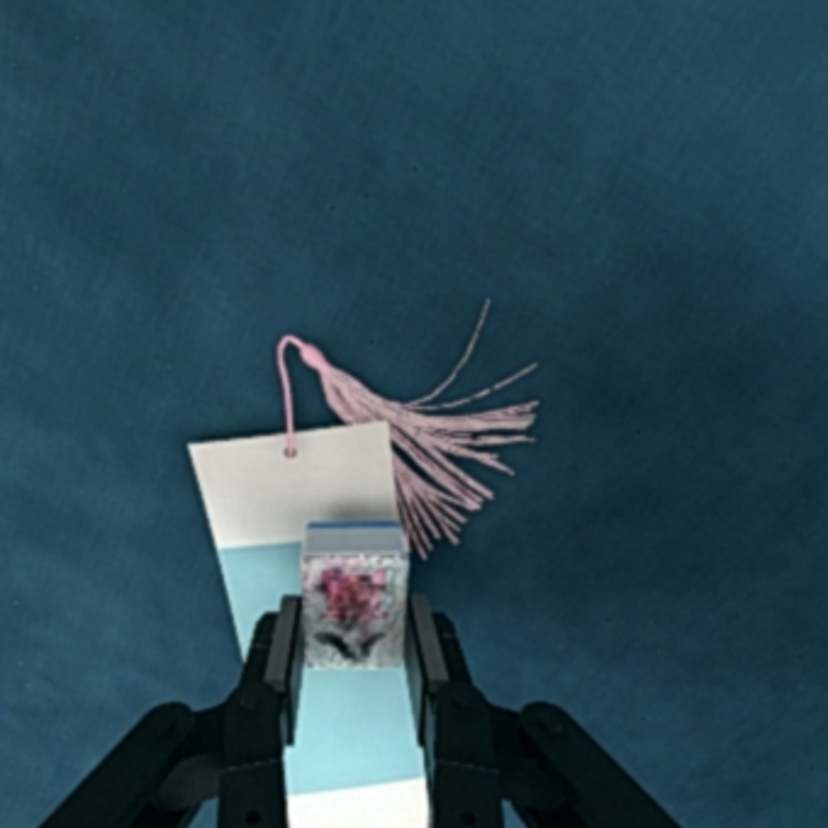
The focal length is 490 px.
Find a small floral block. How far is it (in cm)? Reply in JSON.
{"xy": [334, 561], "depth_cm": 14.5}
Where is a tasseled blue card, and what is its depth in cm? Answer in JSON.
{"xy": [261, 500], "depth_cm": 17.6}
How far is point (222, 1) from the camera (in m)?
0.132
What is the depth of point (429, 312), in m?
0.158
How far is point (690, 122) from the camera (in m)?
0.141
